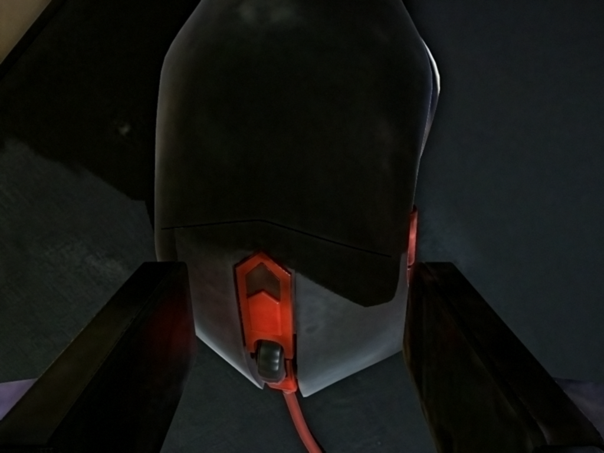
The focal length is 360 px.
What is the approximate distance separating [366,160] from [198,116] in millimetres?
33

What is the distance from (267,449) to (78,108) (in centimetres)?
14.2

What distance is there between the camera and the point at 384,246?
0.075 meters

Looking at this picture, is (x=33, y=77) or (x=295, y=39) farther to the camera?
(x=33, y=77)

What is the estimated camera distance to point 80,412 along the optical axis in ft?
0.112

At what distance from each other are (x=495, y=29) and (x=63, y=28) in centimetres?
11.2

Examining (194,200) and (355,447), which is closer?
(194,200)

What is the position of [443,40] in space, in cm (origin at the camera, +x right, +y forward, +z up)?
(3.4, 8.6, 4.4)

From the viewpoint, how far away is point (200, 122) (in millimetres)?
68

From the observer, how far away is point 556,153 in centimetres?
9.1

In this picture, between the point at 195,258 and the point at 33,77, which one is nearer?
the point at 195,258

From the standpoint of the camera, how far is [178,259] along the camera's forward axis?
8.4cm

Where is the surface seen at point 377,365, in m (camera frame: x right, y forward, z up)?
(0.026, 0.124, -0.048)

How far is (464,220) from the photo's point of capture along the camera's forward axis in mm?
101

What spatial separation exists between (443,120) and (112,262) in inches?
4.49

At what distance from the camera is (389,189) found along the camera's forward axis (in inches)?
2.79

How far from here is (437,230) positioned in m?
0.103
